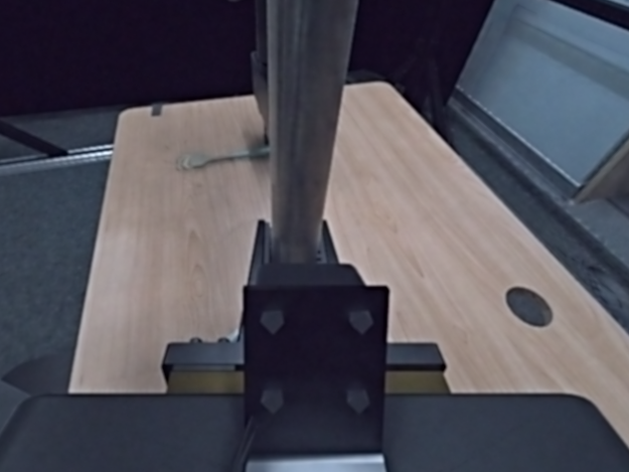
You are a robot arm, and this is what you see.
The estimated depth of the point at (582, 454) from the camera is 8.4 cm.
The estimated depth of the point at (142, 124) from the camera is 58.2 cm.
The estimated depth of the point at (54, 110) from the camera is 143.7 cm.
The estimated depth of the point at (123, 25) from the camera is 122.6 cm.
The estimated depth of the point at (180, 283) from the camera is 40.6 cm.
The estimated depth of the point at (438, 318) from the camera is 42.4 cm.
